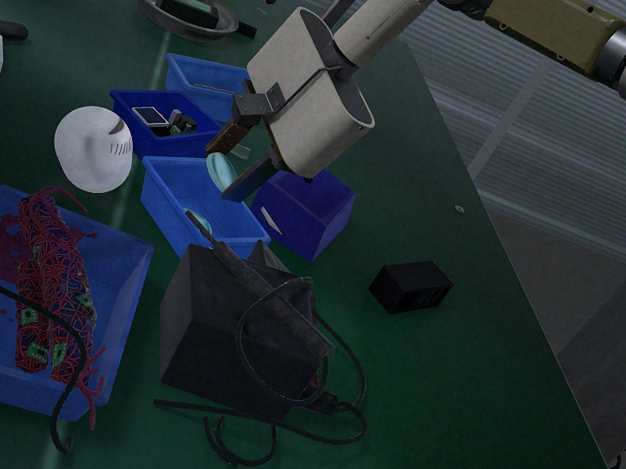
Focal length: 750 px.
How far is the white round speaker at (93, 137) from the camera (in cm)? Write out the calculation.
Physical size ~ 9.0 cm
Endpoints: (93, 106), (93, 192)
Size in pixels = 192 - 106 = 86 px
Distance = focal length * physical size / size in pixels = 750 * 9.0 / 86 = 78.5 cm
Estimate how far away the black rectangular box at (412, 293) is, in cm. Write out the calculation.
Physical size ~ 5.8 cm
Endpoints: (407, 263), (415, 310)
Size in pixels = sqrt((415 - 407)**2 + (310 - 263)**2) = 48 px
Distance = focal length * physical size / size in pixels = 750 * 5.8 / 48 = 90.6 cm
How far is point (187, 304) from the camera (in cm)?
62.9
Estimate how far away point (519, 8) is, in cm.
61.7
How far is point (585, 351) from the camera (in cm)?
104.5
